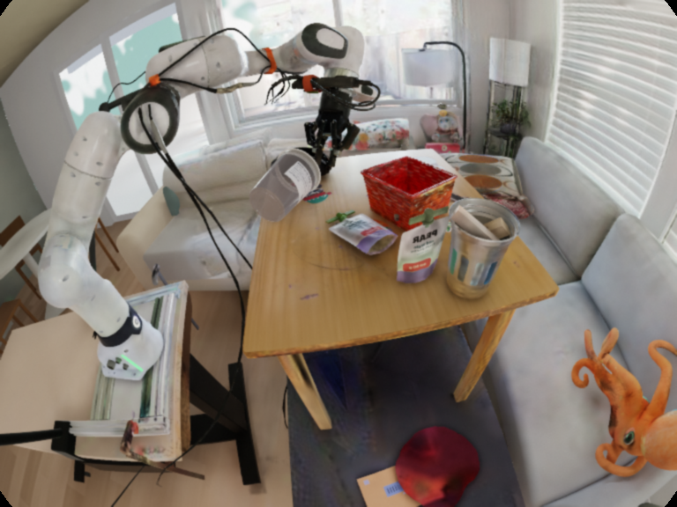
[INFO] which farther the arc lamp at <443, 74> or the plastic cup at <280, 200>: arc lamp
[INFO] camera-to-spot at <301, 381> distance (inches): 20.1
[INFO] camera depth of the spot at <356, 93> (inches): 23.3
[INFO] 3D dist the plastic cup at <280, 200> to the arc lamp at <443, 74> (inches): 59.7
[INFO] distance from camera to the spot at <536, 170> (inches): 51.2
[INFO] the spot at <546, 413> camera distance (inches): 26.1
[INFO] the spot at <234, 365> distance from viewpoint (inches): 48.8
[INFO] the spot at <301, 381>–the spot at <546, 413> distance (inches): 32.5
